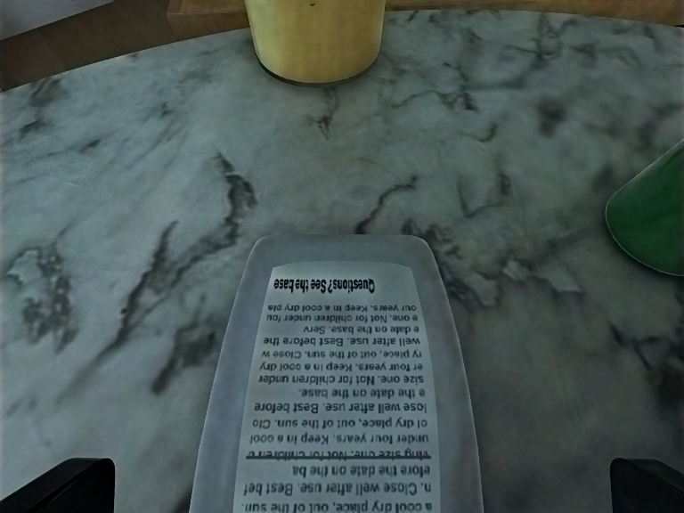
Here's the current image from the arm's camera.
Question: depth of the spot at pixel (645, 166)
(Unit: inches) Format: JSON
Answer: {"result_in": 6.5}

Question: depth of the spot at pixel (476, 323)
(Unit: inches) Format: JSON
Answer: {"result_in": 5.0}

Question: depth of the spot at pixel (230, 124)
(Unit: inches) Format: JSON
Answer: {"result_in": 6.9}

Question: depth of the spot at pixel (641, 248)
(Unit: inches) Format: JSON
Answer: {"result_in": 5.2}

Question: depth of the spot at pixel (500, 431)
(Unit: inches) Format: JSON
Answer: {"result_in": 4.3}

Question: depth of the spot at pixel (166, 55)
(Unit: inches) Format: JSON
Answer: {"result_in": 8.0}

